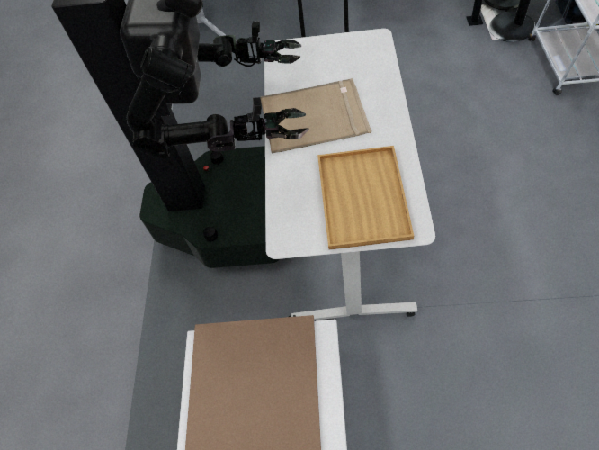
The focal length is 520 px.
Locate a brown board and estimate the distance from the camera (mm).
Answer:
(244,391), 1905 mm

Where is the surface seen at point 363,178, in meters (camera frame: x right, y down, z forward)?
(0.245, -0.176, 1.976)

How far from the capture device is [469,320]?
2450 millimetres

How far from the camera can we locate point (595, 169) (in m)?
2.856

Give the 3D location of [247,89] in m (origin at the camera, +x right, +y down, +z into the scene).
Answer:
(-0.344, -0.904, 3.501)

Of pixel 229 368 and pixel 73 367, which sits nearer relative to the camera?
pixel 229 368

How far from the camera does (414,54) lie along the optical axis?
3.532 m

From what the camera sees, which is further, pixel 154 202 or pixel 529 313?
pixel 154 202

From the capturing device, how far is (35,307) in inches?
107.78

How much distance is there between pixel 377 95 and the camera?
2220 mm

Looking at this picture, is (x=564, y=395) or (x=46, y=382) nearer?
(x=564, y=395)

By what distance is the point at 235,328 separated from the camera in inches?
80.59

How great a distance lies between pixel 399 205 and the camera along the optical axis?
1.890 meters

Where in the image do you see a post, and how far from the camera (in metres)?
(511, 32), 3.508 metres

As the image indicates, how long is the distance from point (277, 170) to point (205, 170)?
757 millimetres

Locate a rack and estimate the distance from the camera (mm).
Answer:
(578,51), 2933 mm

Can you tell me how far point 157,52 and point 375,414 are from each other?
168.4 cm

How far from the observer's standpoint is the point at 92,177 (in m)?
3.200

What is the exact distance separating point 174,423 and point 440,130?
2.181 m

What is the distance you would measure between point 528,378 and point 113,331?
6.473ft

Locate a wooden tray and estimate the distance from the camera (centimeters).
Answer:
(358, 208), 190.5 centimeters
